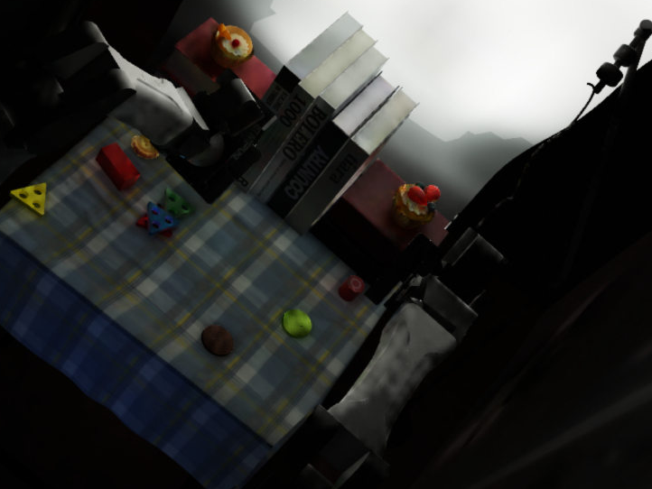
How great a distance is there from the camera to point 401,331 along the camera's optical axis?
3.874 feet

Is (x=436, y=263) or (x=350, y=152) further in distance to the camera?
(x=350, y=152)

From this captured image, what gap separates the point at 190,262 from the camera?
167.1 centimetres

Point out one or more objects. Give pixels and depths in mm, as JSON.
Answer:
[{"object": "blue triangle block", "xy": [164, 226], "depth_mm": 1663}, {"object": "lime green round disc", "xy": [302, 326], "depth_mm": 1694}, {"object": "berry cupcake", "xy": [412, 211], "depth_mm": 1723}, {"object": "green triangle block", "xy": [179, 202], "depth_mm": 1707}, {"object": "grey book", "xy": [391, 115], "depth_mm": 1696}]

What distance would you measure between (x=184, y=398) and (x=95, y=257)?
0.22 meters

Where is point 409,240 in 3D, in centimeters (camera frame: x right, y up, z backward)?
(12.2, 0.6, -174.8)

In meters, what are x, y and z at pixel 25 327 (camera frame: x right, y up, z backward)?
(-0.416, -0.116, -1.657)

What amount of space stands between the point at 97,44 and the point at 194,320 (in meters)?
0.50

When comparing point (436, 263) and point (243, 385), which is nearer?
point (436, 263)

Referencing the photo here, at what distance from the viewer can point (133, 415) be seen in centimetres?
166.8

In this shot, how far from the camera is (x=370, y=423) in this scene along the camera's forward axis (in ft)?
3.60

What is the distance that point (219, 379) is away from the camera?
159.1cm

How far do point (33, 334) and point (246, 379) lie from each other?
12.05 inches

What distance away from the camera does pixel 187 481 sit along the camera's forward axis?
2.15 metres

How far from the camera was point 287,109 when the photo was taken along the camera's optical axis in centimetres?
164.4

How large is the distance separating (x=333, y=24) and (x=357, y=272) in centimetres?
36.8

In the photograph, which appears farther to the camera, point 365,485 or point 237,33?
point 237,33

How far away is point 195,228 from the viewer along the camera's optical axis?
1.71 meters
